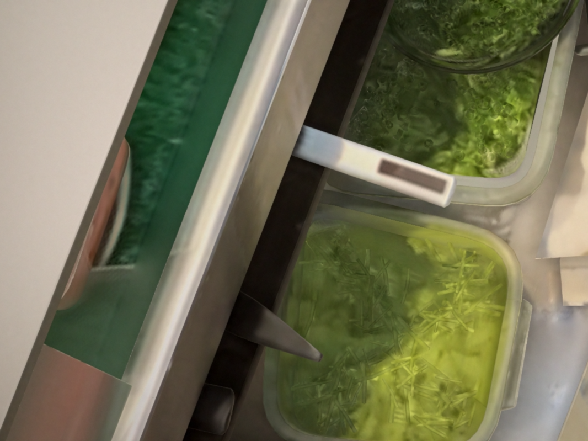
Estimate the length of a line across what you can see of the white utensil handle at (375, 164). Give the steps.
Real size ≈ 2.1 cm
Opposite edges: (369, 182), (380, 151)
Size in the image = √((380 − 369)² + (182 − 151)²) = 33 px
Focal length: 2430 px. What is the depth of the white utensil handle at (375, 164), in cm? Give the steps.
Distance = focal length × real size ÷ size in the image = 2430 × 2.1 ÷ 33 = 154.6 cm
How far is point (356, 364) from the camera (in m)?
1.762
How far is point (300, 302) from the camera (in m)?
1.773
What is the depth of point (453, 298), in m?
1.738
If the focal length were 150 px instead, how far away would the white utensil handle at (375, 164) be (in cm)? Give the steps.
Distance = focal length × real size ÷ size in the image = 150 × 2.1 ÷ 33 = 9.5 cm
